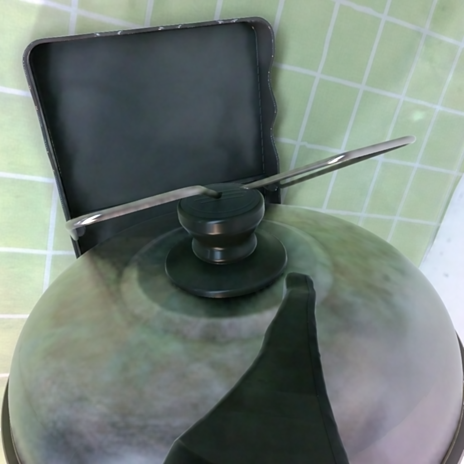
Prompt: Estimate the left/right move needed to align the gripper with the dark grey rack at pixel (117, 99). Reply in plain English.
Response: Roughly 129 mm to the left for the dark grey rack at pixel (117, 99).

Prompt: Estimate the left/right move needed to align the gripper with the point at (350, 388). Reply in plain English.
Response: Roughly 11 mm to the left for the point at (350, 388).

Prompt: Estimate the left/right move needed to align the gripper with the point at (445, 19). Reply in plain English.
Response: Roughly 86 mm to the right for the point at (445, 19).

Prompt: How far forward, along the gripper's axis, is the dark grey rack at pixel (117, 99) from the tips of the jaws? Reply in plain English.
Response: 166 mm in the pointing direction.

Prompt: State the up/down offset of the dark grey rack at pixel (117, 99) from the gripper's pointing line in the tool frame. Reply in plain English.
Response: Roughly 20 mm up.

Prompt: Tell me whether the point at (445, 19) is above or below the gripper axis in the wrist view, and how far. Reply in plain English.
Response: About 59 mm up.

